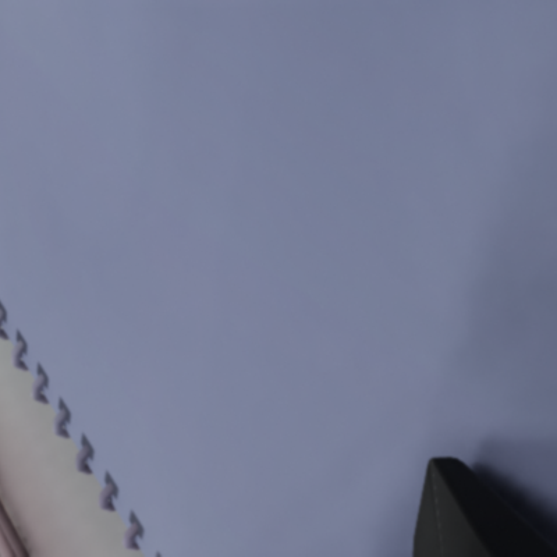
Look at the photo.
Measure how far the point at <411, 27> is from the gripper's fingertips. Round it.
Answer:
5 centimeters
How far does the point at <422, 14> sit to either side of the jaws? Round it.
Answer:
right: 2 centimeters
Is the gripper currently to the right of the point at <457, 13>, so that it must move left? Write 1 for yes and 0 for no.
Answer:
0
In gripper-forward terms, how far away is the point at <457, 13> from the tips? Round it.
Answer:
1 centimeter
